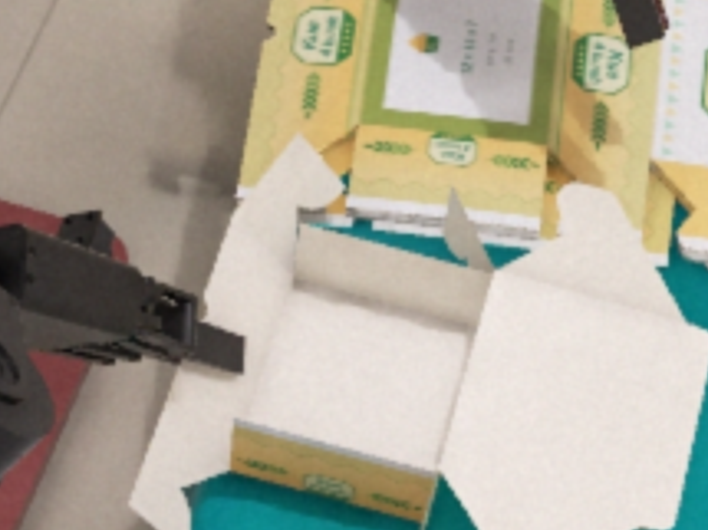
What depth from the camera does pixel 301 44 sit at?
1601mm

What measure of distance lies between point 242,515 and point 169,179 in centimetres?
59.3

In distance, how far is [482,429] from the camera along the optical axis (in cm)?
138.4

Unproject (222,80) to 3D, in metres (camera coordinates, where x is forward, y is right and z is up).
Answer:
(2.027, -0.109, 0.153)

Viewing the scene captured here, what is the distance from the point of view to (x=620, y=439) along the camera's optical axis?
138.9 cm

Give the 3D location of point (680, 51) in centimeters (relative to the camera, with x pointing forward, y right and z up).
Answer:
(161.1, 21.6, 14.2)

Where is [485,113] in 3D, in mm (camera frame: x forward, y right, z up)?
(1576, 85, 98)

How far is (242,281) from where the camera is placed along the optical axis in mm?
1465

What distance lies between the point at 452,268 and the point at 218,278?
0.14 meters

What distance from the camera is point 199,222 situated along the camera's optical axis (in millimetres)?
1950

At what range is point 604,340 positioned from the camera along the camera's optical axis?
1.42 metres

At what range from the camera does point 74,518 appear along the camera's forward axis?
1802 millimetres

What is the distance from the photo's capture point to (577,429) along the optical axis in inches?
54.71

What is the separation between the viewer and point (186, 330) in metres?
1.36
